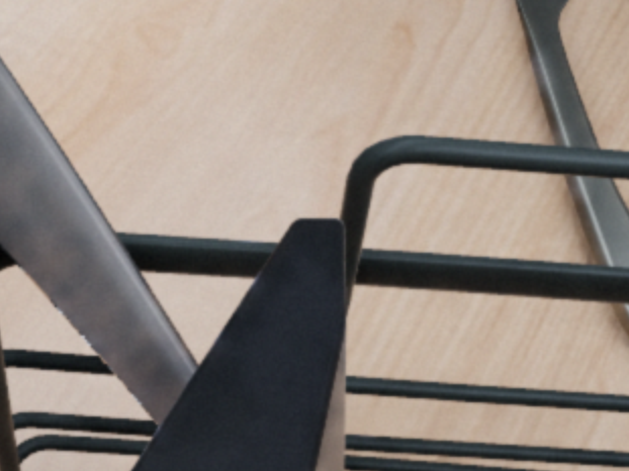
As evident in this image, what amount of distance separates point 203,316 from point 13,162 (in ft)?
0.514

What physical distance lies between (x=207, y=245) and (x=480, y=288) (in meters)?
0.031

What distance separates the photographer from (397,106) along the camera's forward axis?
312 millimetres

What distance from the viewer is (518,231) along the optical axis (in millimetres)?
290

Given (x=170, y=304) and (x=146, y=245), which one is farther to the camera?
(x=170, y=304)

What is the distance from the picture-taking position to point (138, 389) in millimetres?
124

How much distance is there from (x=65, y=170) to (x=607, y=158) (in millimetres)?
55

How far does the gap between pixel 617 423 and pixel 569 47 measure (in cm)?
12.6

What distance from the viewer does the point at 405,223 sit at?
0.943 feet

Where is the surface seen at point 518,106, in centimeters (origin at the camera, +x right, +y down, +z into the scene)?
(5.9, -3.8, 31.6)

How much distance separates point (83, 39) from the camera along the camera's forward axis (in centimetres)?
31.5

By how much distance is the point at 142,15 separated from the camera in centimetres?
32.3

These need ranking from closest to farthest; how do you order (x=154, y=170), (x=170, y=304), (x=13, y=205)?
1. (x=13, y=205)
2. (x=170, y=304)
3. (x=154, y=170)

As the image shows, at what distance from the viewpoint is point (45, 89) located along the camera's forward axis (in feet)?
0.992

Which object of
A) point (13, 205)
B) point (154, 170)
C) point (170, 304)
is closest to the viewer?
point (13, 205)

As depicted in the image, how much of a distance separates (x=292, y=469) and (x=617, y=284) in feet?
0.237

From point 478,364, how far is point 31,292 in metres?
0.109

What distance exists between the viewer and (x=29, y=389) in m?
0.250

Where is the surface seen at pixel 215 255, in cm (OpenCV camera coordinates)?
(-1.1, 0.2, 12.2)

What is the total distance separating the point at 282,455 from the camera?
6.3 centimetres

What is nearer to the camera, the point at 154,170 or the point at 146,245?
the point at 146,245

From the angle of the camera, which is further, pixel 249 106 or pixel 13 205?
pixel 249 106

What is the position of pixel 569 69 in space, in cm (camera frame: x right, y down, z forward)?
(7.5, -4.9, 31.9)
